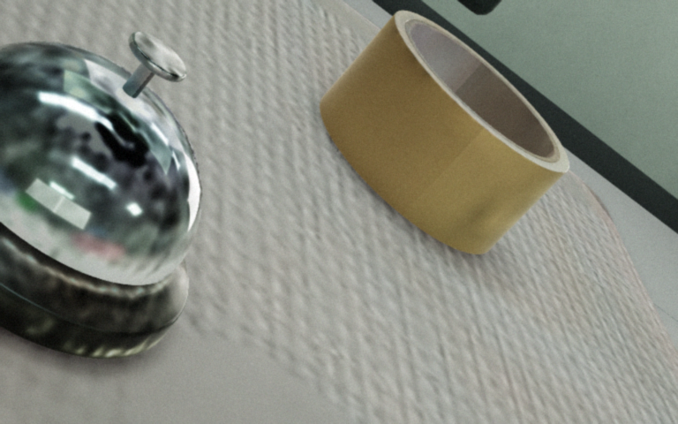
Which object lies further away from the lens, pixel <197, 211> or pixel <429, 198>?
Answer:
Pixel <429, 198>.
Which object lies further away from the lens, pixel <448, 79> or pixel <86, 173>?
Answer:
Pixel <448, 79>.
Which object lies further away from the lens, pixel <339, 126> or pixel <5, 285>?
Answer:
Pixel <339, 126>.
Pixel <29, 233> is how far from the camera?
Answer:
About 28.2 centimeters.
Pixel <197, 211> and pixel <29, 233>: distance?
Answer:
About 4.4 centimeters.
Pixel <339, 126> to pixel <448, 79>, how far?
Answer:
About 7.6 centimeters.
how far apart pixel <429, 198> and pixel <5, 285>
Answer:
About 24.3 centimeters.
